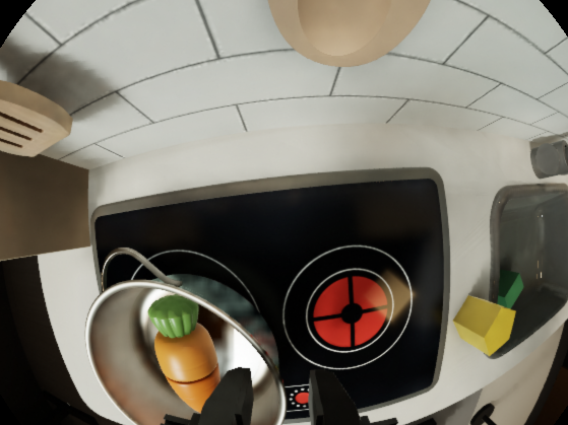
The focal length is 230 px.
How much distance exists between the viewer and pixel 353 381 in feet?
0.436

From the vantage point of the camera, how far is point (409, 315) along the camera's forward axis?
0.135 m

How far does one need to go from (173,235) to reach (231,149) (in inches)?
2.71

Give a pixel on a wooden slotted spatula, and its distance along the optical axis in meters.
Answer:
(45, 127), 0.047 meters

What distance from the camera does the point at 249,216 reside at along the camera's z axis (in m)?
0.141

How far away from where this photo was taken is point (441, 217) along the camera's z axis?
0.140 meters

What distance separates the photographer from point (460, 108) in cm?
11.3

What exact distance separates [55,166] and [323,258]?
205mm

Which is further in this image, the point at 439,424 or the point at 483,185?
the point at 439,424

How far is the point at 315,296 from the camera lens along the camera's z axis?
5.40 inches

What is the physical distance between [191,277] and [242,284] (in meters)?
0.033

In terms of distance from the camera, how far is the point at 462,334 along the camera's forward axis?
0.422ft

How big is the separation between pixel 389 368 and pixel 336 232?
4.52 inches

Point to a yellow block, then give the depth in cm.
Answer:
(486, 333), 9.9 cm

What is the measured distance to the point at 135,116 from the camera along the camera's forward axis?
9.8 cm

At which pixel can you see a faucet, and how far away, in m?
(542, 160), 0.127 m

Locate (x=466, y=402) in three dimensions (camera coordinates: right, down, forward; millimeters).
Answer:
(359, 369, 236)

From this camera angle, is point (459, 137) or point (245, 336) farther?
point (459, 137)

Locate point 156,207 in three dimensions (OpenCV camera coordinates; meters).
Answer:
(-0.087, -0.004, 0.142)
